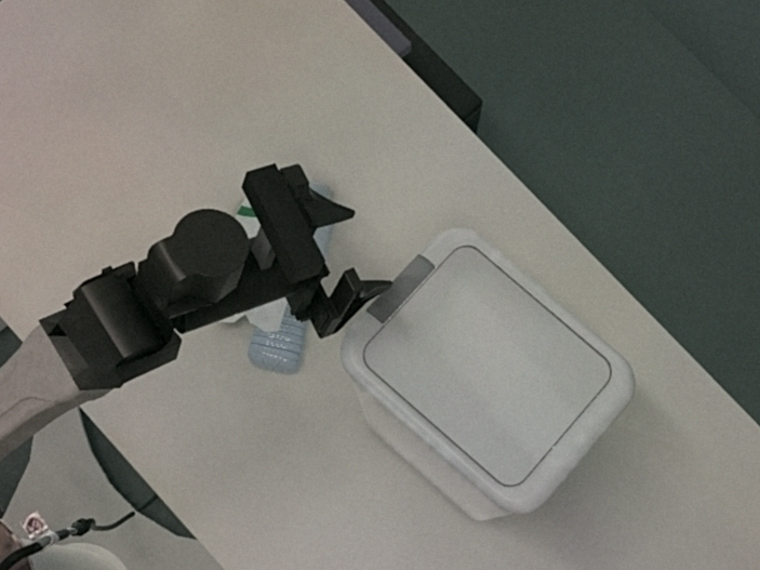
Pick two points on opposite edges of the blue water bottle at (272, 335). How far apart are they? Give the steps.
Actual size ≈ 6.3 cm
Endpoints: (253, 331), (304, 343)
Size in the image = √((304 - 253)² + (343 - 331)²) = 52 px
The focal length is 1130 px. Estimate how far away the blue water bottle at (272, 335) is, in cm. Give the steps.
Depth = focal length × actual size / size in the image = 1130 × 6.3 / 52 = 136.9 cm
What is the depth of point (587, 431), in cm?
105.3
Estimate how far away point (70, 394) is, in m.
0.876
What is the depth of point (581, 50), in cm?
235.8
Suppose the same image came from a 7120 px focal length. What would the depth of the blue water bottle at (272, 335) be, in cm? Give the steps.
Depth = focal length × actual size / size in the image = 7120 × 6.3 / 52 = 862.6 cm
